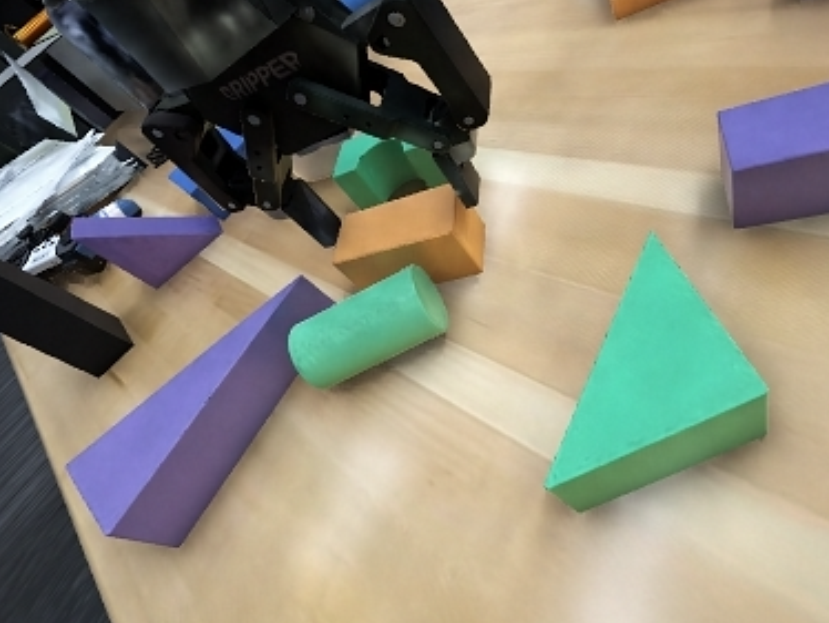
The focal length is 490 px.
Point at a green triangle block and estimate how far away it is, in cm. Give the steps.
Position in the image: (666, 415)
Edges: (594, 363), (764, 434)
Size in pixels = √((764 − 594)² + (434 − 363)²) = 184 px
Actual size ≈ 6.1 cm
Depth = focal length × actual size / size in pixels = 490 × 6.1 / 184 = 16.2 cm
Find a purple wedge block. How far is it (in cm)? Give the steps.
Position in the image: (160, 242)
Edges: (147, 217), (148, 283)
Size in pixels = √((148 − 147)² + (283 − 217)²) = 66 px
Actual size ≈ 5.6 cm
Depth = focal length × actual size / size in pixels = 490 × 5.6 / 66 = 41.6 cm
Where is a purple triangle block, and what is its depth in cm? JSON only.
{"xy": [171, 457], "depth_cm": 24.1}
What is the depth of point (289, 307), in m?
0.275
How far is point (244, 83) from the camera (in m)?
0.195
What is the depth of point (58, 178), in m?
0.583
